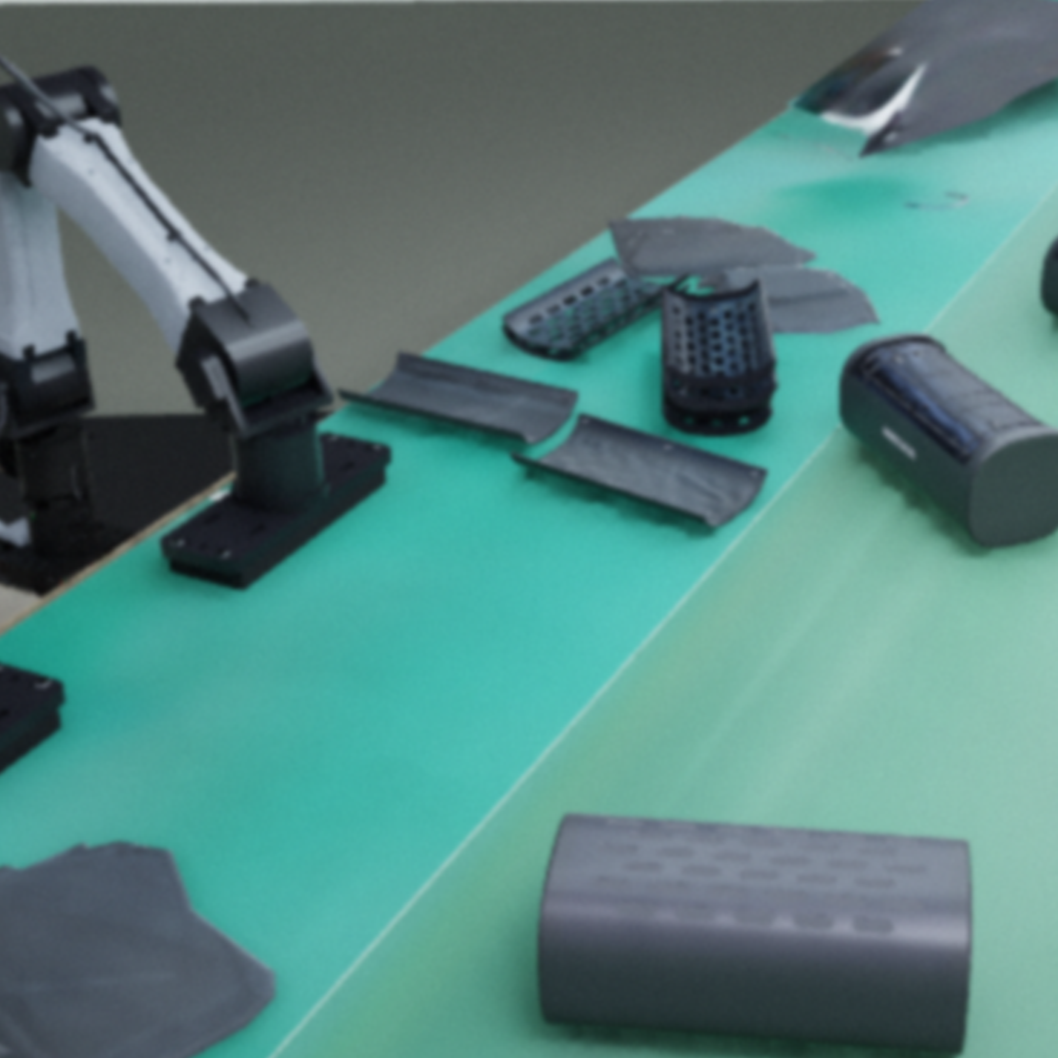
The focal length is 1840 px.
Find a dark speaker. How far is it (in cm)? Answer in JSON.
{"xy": [671, 935], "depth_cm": 86.0}
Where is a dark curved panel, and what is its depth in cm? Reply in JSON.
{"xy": [688, 487], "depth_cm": 141.9}
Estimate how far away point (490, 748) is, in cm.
112.0
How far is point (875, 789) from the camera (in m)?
1.087
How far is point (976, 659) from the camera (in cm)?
121.4
